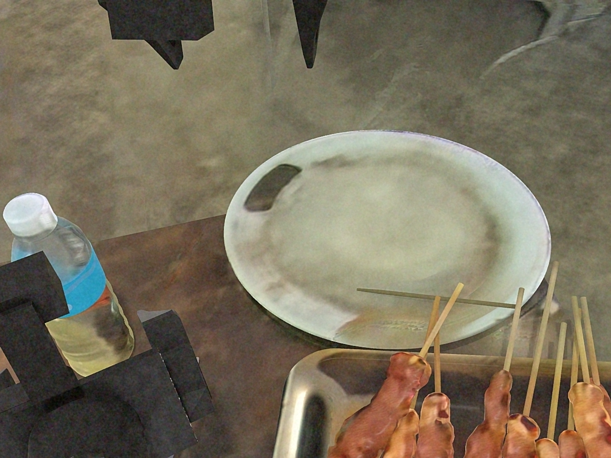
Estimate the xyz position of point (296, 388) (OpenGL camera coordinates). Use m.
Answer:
(-0.007, -0.123, -0.494)

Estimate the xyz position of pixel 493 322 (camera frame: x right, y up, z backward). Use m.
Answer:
(0.157, -0.078, -0.535)

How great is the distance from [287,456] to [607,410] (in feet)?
0.758

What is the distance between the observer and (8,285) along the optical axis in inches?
11.45

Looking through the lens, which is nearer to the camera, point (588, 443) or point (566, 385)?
point (588, 443)

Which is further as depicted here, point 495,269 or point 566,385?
point 495,269

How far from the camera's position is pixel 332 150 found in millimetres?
709

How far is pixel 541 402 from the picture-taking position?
0.500m

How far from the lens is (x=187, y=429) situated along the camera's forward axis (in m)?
0.356

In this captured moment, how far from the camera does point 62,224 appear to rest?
18.26 inches

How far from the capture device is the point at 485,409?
474 millimetres

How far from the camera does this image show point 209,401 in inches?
14.84

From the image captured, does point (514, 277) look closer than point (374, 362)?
No

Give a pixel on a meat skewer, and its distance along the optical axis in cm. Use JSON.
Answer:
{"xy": [437, 411], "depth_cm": 46.8}

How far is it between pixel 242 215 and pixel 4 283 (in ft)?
1.201

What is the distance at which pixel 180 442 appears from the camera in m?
0.357

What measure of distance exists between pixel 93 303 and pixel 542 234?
0.401 metres

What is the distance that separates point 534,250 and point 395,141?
0.658 feet
